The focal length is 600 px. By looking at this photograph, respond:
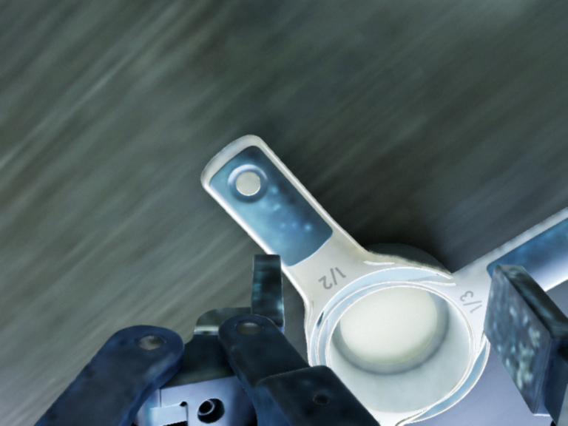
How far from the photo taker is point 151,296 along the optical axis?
268 millimetres

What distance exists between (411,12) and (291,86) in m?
0.054

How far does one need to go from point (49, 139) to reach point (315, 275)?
12.1cm

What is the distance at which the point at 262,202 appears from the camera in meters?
0.216

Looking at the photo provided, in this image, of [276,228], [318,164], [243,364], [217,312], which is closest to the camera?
[243,364]

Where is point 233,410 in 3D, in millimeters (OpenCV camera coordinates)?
(-10, 39, 117)

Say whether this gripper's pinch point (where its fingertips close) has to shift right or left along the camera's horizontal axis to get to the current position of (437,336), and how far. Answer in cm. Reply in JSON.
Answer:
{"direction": "right", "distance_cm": 4.0}

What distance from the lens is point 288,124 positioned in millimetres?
243

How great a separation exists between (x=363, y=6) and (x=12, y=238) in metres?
0.175

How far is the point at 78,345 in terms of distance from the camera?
27.6cm

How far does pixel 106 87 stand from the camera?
23.8 centimetres

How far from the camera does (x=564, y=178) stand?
252mm

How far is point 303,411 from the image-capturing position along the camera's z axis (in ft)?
0.289

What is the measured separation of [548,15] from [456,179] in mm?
72

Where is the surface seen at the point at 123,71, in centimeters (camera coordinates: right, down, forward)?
(-6.3, -5.6, 23.6)

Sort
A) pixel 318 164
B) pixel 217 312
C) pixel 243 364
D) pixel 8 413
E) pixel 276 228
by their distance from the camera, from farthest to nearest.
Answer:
pixel 8 413 > pixel 318 164 > pixel 276 228 > pixel 217 312 > pixel 243 364

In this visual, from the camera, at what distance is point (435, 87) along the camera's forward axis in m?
0.239

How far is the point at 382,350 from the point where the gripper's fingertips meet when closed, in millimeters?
106

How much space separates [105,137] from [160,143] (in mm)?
22

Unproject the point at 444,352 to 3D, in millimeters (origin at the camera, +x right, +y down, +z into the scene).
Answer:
(69, 60, 261)

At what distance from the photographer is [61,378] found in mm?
281

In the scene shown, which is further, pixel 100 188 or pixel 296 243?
pixel 100 188

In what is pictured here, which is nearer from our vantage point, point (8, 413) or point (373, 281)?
point (373, 281)

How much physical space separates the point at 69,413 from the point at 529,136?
213mm

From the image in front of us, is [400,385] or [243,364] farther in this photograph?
[400,385]

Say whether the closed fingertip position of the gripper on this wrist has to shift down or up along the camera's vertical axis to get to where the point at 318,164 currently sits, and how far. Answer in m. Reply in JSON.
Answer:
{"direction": "up", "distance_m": 0.040}

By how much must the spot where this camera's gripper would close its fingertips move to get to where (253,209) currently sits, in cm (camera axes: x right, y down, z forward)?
(-3.9, -2.2, 4.7)
